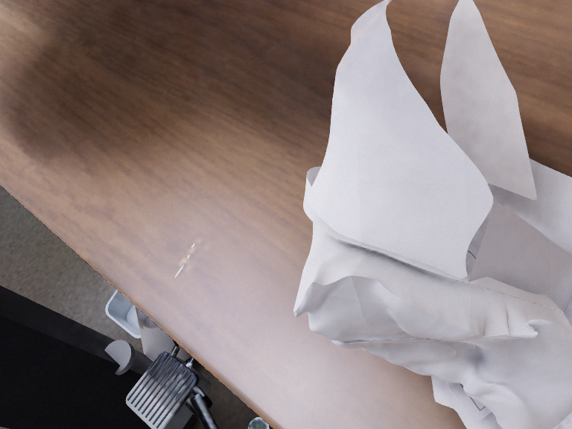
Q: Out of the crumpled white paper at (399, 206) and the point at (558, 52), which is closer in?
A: The crumpled white paper at (399, 206)
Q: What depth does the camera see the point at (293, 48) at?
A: 41.0 centimeters
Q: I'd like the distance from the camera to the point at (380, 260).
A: 21.7 centimeters
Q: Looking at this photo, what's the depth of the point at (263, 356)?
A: 31.3 centimeters
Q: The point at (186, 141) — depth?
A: 40.4 centimeters
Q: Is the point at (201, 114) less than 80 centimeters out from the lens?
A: Yes
